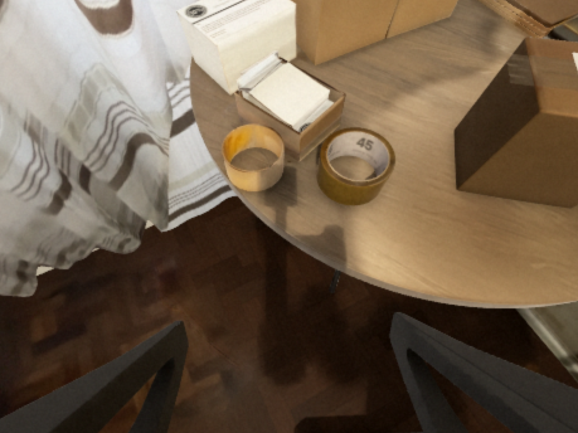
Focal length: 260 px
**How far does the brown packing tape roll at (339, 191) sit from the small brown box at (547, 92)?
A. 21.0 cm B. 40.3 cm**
A. 21.0 cm

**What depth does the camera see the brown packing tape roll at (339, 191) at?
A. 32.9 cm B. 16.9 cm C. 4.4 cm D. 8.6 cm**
A. 32.9 cm

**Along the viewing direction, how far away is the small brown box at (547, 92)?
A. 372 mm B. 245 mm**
B. 245 mm

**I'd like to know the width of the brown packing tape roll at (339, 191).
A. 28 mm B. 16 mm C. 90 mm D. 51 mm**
C. 90 mm

